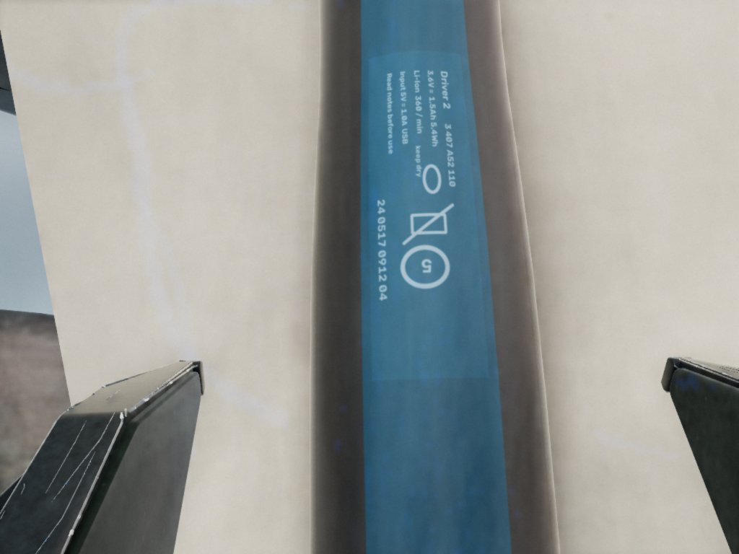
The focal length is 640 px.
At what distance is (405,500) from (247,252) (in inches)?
2.79

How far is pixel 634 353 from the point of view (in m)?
0.139

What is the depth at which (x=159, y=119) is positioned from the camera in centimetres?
14.9

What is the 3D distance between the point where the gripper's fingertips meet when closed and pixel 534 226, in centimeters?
5.7

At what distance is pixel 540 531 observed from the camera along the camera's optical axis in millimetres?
96

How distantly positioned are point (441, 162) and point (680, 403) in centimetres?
5.3

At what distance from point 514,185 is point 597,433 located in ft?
0.192

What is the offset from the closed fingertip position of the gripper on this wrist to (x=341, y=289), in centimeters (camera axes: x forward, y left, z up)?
(0.2, 1.5, 1.3)

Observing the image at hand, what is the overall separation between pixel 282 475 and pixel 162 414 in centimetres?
5.8

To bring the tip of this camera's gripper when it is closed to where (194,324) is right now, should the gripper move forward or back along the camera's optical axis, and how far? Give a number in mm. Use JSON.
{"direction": "forward", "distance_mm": 36}

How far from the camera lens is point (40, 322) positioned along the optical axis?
294mm

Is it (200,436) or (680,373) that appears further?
(200,436)

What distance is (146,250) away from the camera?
14.2 centimetres

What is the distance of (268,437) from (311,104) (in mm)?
76

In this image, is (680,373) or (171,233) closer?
(680,373)

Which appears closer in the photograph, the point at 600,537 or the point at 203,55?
the point at 600,537

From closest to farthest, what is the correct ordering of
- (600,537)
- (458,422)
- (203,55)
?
(458,422) < (600,537) < (203,55)

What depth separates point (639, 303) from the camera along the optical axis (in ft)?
0.464

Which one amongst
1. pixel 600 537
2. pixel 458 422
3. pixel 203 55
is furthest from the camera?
pixel 203 55

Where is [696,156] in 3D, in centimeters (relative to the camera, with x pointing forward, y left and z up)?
(14.9, -7.6, 2.8)

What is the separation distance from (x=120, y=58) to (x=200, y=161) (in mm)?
33

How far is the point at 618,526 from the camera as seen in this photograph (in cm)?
13.1

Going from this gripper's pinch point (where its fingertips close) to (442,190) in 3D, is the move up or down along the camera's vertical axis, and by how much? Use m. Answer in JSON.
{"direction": "up", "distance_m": 0.029}

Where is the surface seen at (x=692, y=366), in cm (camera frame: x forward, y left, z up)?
(9.7, -4.9, -1.4)

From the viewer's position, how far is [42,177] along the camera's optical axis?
0.145 meters

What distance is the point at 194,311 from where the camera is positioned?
139 millimetres

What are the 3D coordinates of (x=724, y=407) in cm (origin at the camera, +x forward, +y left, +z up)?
(8.8, -4.9, -1.8)
